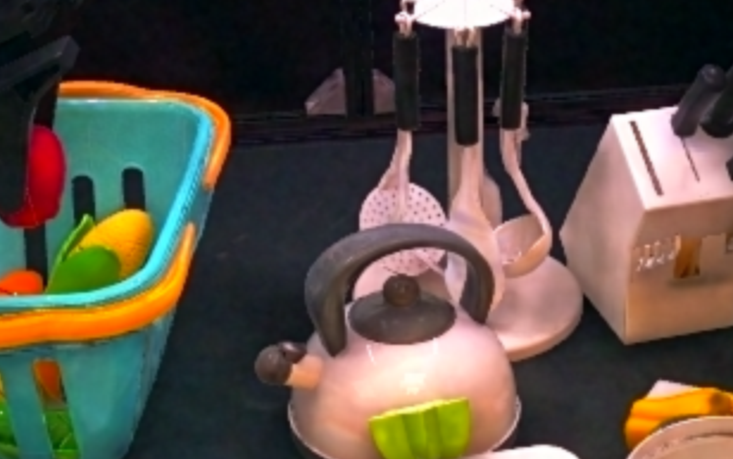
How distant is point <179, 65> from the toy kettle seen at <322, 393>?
around 16.6 in

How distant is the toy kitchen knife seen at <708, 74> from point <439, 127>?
around 14.6 in

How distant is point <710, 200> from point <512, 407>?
around 6.3 in

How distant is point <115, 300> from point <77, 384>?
around 2.4 in

